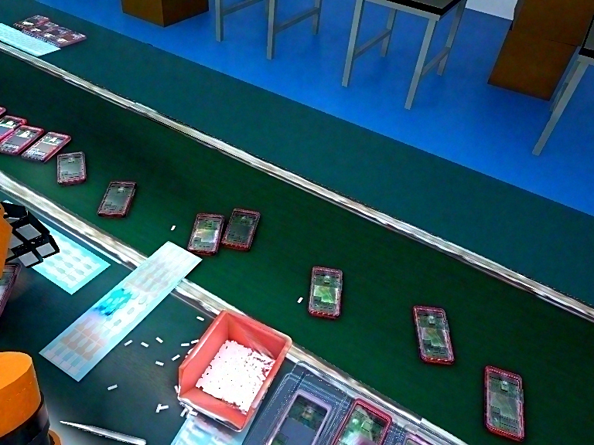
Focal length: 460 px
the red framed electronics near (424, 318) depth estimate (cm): 91
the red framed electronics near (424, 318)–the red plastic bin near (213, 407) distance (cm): 44
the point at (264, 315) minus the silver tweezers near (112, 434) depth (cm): 20
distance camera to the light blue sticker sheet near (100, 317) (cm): 84
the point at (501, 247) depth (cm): 109
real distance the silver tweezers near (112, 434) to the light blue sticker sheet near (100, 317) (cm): 22
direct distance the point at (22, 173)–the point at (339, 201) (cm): 79
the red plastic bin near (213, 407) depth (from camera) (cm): 72
